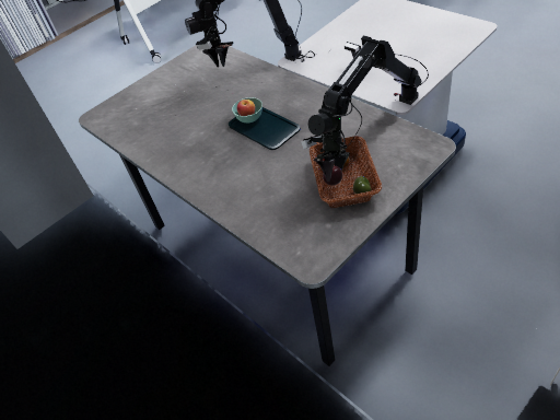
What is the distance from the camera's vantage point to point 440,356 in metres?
2.10

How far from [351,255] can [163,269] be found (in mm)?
1312

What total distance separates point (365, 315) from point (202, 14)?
1.42 m

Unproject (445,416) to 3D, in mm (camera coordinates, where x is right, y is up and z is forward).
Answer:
(619, -771, 1947)

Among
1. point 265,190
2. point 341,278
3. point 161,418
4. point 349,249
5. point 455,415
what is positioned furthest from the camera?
point 341,278

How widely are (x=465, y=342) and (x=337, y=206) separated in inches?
35.33

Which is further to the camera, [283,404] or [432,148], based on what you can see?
[283,404]

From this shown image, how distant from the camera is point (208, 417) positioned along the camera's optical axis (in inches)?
81.75

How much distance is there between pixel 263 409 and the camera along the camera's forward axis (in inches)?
81.29

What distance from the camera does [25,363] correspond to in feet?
7.76

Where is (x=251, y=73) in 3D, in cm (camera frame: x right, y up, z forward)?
(-12.9, 60.7, 232.2)

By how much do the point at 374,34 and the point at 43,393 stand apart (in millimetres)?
2158

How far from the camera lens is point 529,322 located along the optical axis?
2145 millimetres

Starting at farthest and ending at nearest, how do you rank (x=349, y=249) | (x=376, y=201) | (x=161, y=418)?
(x=161, y=418)
(x=376, y=201)
(x=349, y=249)

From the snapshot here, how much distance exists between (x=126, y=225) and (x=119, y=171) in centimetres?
47.5

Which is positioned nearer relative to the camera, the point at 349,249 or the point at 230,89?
the point at 349,249

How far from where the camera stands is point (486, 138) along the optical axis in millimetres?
2902

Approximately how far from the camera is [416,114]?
2.38 meters

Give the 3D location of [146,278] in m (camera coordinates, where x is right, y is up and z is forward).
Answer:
(-0.667, -0.340, 2.593)

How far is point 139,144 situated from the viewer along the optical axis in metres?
2.10

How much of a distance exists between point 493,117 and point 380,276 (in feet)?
4.24

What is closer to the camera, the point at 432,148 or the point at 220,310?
the point at 432,148

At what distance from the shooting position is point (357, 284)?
2387 millimetres
